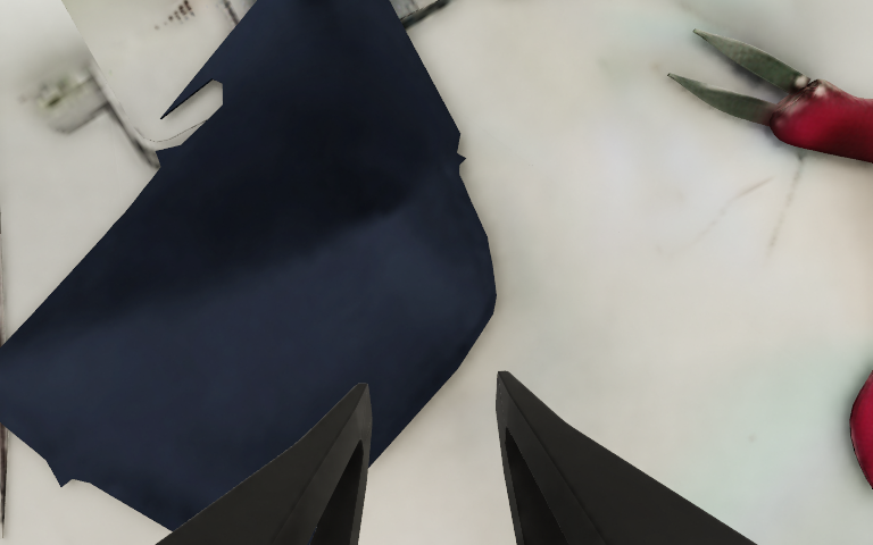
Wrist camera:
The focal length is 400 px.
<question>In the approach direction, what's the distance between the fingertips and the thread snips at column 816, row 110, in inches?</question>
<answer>3.6</answer>
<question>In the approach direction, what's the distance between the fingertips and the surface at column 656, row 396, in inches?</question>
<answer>2.4</answer>
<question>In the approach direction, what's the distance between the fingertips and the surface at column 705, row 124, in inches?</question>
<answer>4.1</answer>
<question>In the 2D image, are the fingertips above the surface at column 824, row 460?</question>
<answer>yes</answer>
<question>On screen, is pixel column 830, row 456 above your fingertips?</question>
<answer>no</answer>
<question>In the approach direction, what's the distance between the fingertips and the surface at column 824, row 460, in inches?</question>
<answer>1.9</answer>
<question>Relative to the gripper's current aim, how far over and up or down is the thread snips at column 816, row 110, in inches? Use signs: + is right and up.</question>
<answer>(6.4, 2.7)</answer>
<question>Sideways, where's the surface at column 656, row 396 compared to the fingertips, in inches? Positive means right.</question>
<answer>4.3</answer>
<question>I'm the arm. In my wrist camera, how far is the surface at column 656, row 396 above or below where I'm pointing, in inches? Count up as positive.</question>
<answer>-2.3</answer>
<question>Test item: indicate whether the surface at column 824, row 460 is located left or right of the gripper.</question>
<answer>right</answer>
